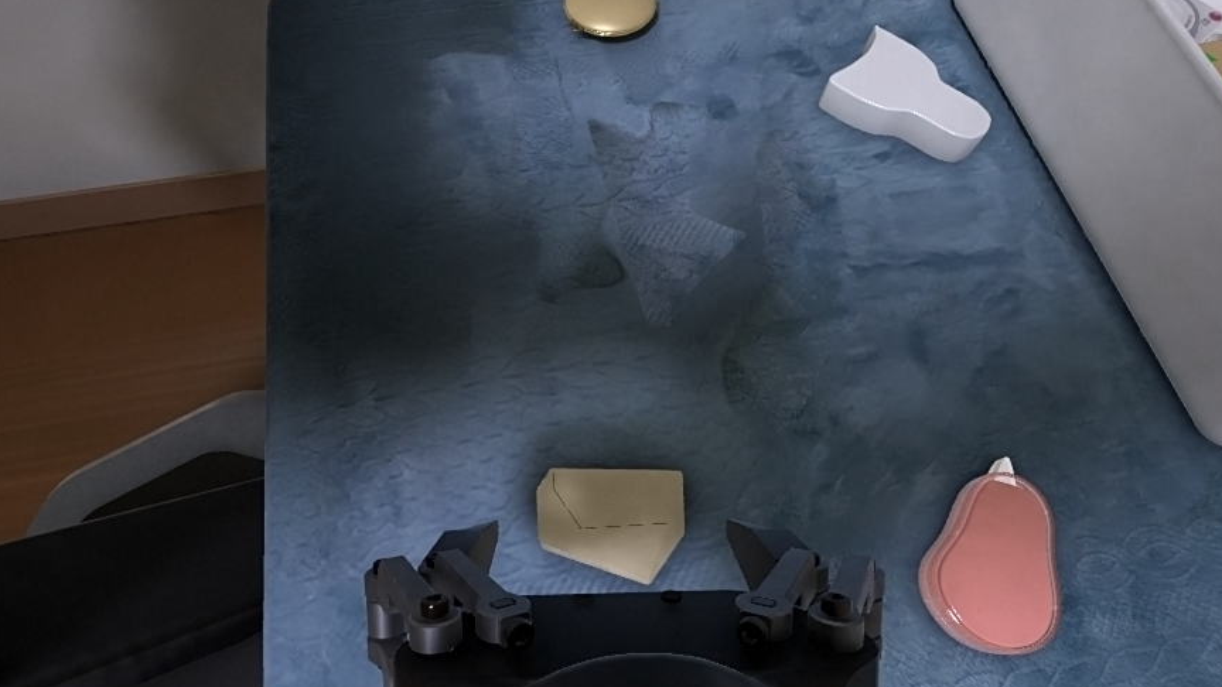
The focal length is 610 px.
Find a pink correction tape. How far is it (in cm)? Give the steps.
Position in the image: (1002, 602)
Endpoints: (979, 477), (995, 654)
Size in pixels = sqrt((995 - 979)^2 + (654 - 477)^2) = 178 px
Actual size ≈ 7.1 cm
Depth = focal length * actual size / size in pixels = 610 * 7.1 / 178 = 24.3 cm
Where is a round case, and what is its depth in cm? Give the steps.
Position in the image: (635, 0)
Endpoints: (563, 2), (657, 2)
Size in pixels = 657 - 563 = 94 px
Actual size ≈ 5.7 cm
Depth = focal length * actual size / size in pixels = 610 * 5.7 / 94 = 37.0 cm
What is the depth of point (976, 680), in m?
0.25
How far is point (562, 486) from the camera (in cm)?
25.5
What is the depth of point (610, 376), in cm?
29.8
